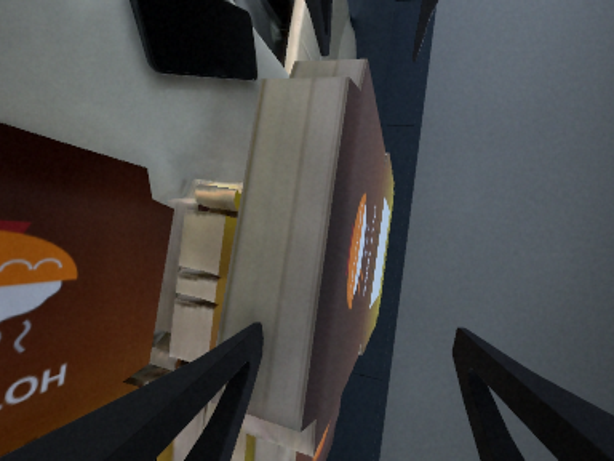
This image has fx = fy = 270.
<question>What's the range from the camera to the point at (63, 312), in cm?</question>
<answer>Its depth is about 19 centimetres.</answer>
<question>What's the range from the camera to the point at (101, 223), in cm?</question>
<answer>Its depth is about 20 centimetres.</answer>
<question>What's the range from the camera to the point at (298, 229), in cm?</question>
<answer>Its depth is about 12 centimetres.</answer>
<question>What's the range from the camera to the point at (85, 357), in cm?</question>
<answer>Its depth is about 21 centimetres.</answer>
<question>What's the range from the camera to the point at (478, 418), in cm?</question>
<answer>Its depth is about 8 centimetres.</answer>
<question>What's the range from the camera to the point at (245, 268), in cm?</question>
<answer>Its depth is about 12 centimetres.</answer>
